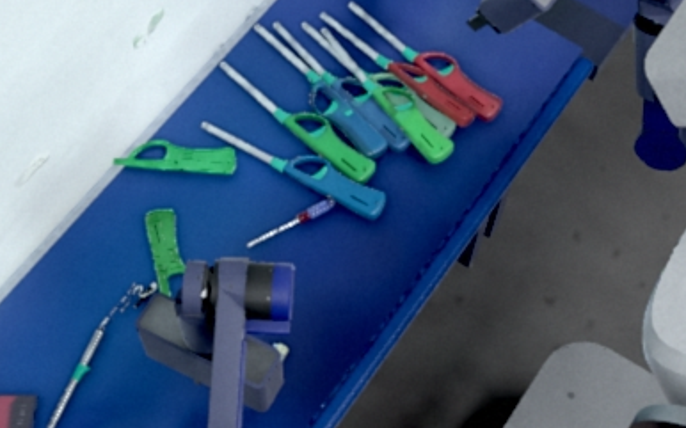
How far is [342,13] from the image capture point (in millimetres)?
1709

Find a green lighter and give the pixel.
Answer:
(402, 114)

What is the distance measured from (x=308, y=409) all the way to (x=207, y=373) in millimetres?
231

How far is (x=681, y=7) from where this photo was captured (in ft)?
2.742

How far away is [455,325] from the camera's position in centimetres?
231.3

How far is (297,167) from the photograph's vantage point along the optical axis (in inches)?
62.82

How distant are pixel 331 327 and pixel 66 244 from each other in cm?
35.3

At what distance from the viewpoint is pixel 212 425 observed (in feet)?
3.517

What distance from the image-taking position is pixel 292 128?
1.609 m

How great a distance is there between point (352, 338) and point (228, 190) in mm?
261

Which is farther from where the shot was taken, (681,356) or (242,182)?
(242,182)

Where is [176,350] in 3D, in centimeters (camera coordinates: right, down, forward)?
(-16.9, 13.9, 123.2)

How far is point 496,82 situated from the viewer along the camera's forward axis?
5.457 ft

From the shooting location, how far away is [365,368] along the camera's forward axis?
1.485 metres

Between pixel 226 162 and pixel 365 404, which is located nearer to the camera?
pixel 226 162

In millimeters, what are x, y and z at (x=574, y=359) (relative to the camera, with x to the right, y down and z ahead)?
(381, 240, 1948)

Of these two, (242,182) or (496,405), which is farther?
(496,405)

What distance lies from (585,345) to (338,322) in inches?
24.40
